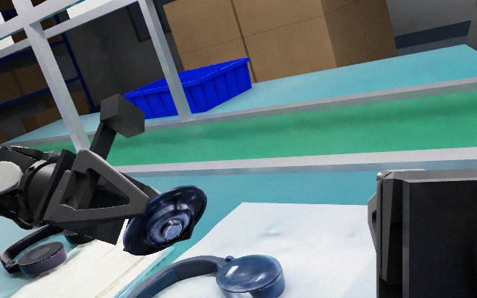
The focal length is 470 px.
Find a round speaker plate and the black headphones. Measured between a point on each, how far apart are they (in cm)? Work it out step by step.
Round speaker plate: pixel (184, 213), depth: about 39.3 cm
Black headphones: pixel (42, 254), depth: about 76.9 cm
Offset in the image plane: about 30.3 cm
Depth offset = 76.9 - 39.3 = 37.6 cm
Straight-line distance = sqrt(offset in the image plane^2 + depth offset^2) = sqrt(30.3^2 + 37.6^2) = 48.3 cm
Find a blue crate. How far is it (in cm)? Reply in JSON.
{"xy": [203, 94], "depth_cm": 165.6}
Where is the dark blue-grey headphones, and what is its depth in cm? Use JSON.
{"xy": [243, 276], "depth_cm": 52.1}
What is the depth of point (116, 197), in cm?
47.1
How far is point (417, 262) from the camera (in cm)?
16.8
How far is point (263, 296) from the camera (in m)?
0.494
